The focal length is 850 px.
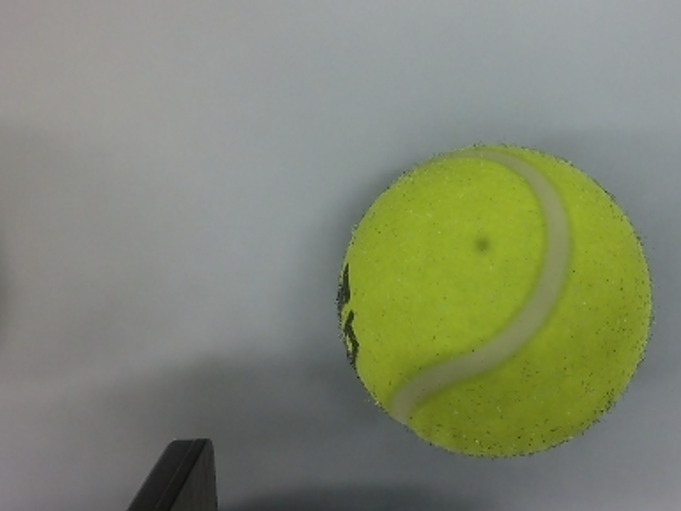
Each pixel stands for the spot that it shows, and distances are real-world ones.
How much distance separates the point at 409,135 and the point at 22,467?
140 mm

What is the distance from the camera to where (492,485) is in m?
0.231

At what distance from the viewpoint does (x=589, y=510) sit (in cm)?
23.0

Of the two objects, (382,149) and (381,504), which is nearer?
(382,149)

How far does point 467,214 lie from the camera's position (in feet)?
0.511

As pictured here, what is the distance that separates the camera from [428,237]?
157mm

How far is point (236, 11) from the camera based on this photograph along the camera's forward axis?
205mm

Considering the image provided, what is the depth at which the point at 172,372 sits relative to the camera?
0.757 ft

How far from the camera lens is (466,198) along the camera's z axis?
0.158 meters

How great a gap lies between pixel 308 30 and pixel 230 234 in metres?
0.055

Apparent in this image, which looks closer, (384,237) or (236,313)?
(384,237)

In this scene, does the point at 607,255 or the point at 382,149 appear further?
the point at 382,149

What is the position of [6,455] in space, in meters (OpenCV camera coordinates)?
(-0.090, 0.054, 0.242)

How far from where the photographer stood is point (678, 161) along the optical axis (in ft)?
0.668

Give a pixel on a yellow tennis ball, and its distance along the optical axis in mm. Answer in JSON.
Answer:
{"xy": [506, 322], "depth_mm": 150}

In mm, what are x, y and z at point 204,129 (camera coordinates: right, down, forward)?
(-33, -31, 213)

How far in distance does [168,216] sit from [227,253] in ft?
0.057

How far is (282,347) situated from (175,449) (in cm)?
10.2
